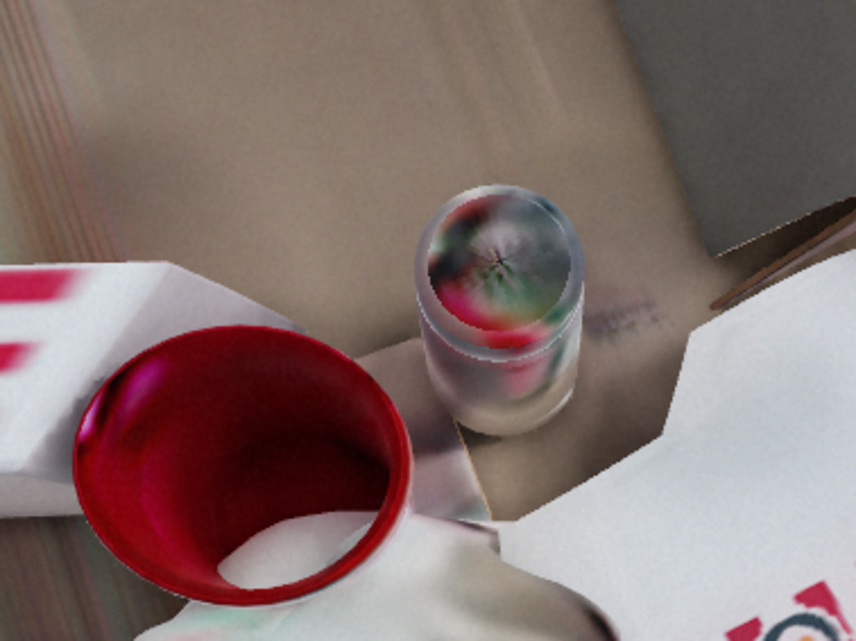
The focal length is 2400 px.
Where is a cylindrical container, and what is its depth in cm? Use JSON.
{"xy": [515, 300], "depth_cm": 81.1}
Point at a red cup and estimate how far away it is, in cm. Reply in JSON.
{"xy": [191, 438], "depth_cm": 88.6}
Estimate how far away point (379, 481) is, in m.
0.905
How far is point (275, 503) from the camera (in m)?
0.903
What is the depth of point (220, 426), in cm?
89.4
